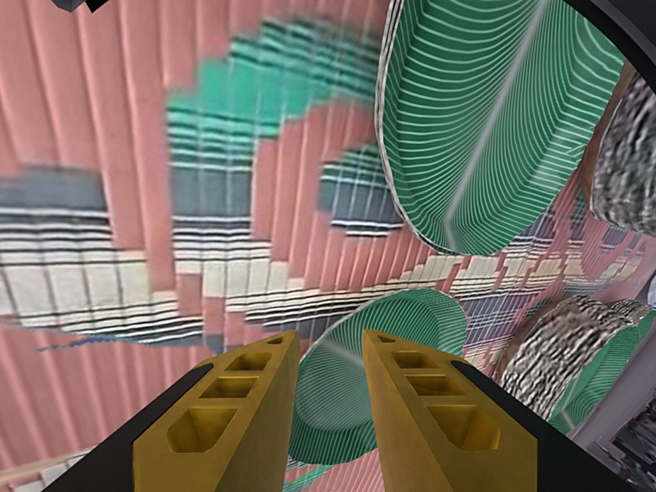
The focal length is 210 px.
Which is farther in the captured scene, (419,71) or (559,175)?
(559,175)

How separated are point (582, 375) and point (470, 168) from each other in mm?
643

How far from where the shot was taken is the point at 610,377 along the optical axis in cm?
52.4

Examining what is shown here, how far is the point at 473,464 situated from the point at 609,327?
2.136ft

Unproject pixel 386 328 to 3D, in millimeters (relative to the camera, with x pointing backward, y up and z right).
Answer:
(-298, -120, 85)

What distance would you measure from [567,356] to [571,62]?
48.5 centimetres

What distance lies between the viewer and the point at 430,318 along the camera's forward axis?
330 mm

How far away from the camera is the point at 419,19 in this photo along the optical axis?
16.5cm

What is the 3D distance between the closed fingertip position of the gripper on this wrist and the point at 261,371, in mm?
40

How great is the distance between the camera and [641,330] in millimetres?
675

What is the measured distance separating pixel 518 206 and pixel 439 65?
220 millimetres

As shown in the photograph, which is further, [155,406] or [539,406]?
[539,406]

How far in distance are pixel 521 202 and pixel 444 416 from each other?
1.168ft

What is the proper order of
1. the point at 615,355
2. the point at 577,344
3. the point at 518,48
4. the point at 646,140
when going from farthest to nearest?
the point at 615,355, the point at 577,344, the point at 646,140, the point at 518,48

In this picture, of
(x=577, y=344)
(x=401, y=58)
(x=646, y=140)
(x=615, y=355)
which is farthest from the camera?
(x=615, y=355)

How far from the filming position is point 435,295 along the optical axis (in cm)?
28.0

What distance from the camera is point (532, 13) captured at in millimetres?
200

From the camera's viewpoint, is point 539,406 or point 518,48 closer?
point 518,48

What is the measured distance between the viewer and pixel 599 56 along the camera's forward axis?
233mm

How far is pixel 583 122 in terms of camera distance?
0.262 meters

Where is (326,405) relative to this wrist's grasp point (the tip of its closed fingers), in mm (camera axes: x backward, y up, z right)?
(-216, -197, -4)

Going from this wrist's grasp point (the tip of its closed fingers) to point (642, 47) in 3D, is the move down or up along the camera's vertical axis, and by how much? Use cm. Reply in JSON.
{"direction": "up", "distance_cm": 5.0}

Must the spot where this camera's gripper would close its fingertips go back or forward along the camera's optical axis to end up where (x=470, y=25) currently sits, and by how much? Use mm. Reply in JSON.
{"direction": "forward", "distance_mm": 90}

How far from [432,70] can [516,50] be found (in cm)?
10.8

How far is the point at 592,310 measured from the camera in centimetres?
43.1

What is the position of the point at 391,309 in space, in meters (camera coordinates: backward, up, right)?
(-0.287, -0.088, 0.088)

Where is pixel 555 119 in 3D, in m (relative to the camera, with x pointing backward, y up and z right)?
(-0.265, 0.163, 0.292)
